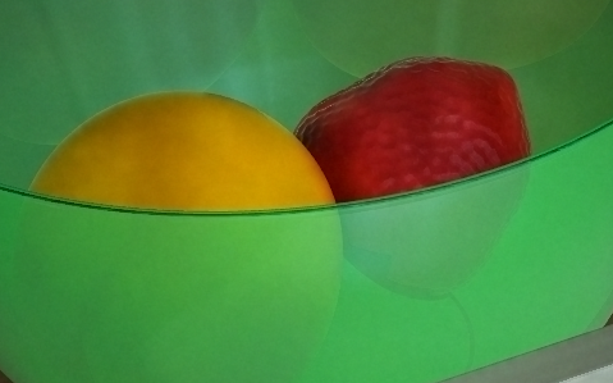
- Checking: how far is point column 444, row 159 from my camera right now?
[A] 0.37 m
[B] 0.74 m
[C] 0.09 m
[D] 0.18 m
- [A] 0.37 m
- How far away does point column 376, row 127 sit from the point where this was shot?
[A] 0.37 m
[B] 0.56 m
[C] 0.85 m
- [A] 0.37 m
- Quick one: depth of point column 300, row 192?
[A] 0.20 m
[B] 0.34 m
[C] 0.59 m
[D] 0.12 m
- [B] 0.34 m
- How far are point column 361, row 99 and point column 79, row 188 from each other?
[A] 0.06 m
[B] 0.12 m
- [A] 0.06 m
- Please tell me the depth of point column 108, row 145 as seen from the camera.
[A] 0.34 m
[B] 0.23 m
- [A] 0.34 m
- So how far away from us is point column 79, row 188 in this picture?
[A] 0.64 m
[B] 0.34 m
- [B] 0.34 m
